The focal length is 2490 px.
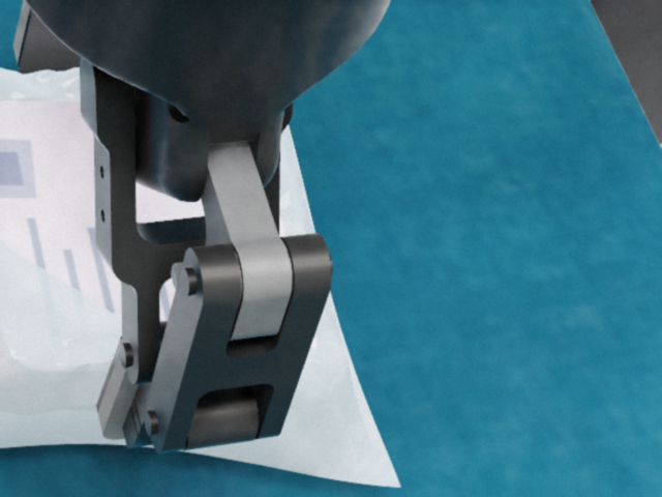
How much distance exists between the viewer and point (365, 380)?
60.0cm

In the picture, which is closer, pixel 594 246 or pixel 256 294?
pixel 256 294

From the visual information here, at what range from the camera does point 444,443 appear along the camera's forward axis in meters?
0.600

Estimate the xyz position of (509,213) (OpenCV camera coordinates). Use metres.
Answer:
(0.046, -0.009, 0.643)

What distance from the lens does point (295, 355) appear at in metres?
0.462

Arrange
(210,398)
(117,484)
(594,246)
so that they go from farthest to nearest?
(594,246) > (117,484) > (210,398)

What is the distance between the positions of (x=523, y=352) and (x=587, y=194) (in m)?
0.056

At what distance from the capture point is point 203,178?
1.489 feet

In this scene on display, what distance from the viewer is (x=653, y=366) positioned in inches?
25.11

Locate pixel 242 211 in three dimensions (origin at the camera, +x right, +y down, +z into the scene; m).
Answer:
(-0.016, -0.007, 0.449)

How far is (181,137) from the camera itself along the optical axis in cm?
44.9

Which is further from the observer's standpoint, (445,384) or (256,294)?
(445,384)

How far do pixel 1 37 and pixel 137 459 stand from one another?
11.4 cm

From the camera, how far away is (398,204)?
0.630 meters

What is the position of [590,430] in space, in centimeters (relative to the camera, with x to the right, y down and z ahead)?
(6.5, 4.5, 62.0)

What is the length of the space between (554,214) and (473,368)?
2.23 inches

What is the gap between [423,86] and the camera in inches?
25.71

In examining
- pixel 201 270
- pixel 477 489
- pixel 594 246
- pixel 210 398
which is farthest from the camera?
pixel 594 246

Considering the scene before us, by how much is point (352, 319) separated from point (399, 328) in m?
0.013

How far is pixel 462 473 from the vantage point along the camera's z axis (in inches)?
23.54

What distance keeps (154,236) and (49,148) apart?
7.7 cm

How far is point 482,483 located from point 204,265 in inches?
7.07

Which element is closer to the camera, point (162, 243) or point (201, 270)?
point (201, 270)
